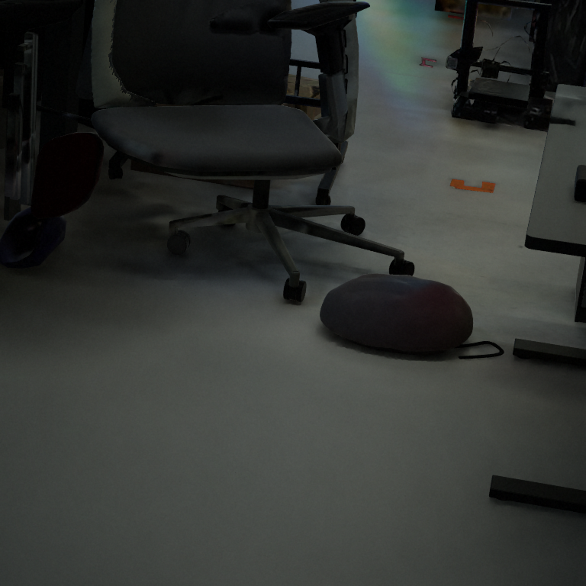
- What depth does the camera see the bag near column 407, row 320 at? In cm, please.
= 431
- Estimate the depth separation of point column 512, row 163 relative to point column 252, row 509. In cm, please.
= 249
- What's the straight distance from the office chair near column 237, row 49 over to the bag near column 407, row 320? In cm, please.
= 117
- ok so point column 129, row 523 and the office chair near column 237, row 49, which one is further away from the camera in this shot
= office chair near column 237, row 49
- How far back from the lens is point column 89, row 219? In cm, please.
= 510
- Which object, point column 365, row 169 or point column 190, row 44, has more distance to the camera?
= point column 365, row 169
